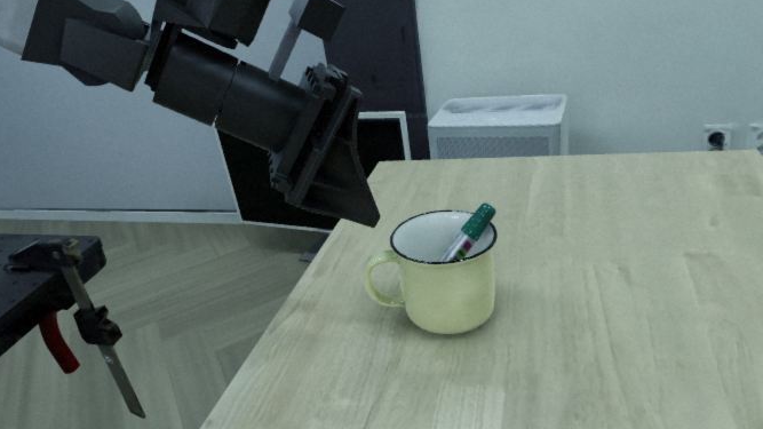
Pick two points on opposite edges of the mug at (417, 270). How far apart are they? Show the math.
Real span: about 11.8 cm
Edges: (362, 268), (494, 274)
Apparent span = sqrt((494 - 362)^2 + (274 - 268)^2) = 132 px
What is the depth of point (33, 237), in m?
0.719
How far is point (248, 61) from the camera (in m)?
2.028
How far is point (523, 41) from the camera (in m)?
1.672
